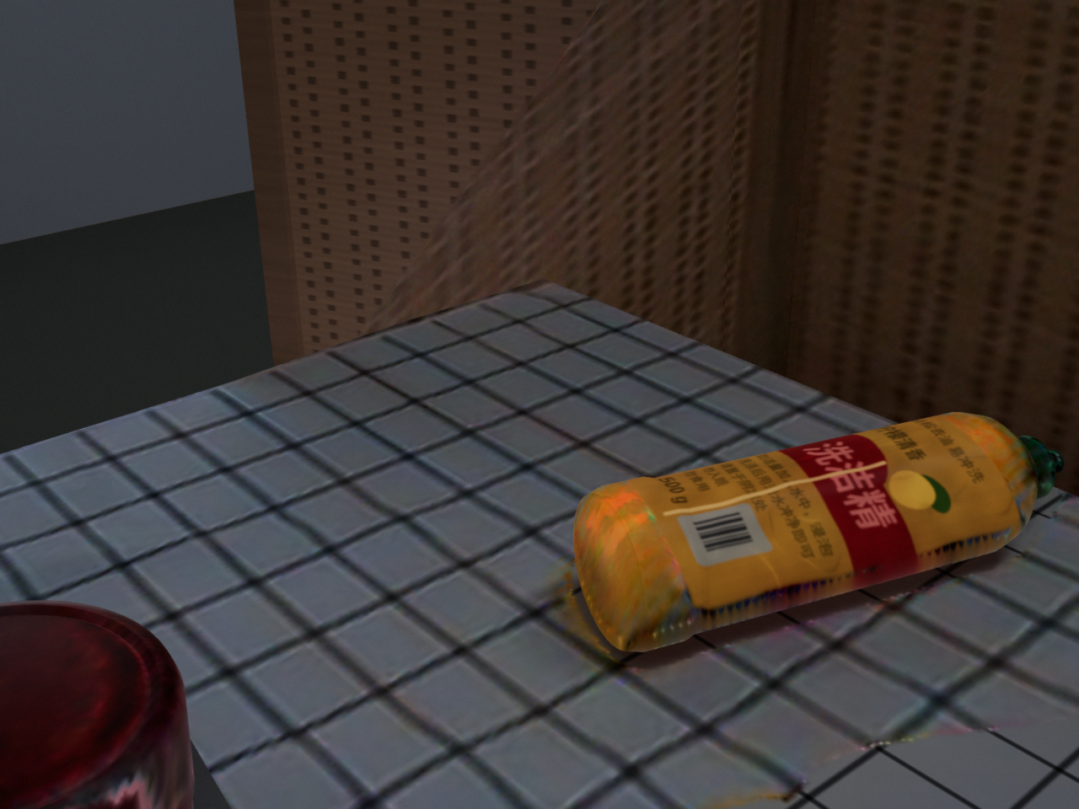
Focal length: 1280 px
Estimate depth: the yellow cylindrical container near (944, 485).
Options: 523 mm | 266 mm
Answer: 523 mm
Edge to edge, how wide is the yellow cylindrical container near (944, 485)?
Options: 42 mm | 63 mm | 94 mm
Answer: 63 mm
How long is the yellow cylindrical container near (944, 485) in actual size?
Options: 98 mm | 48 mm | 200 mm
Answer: 200 mm
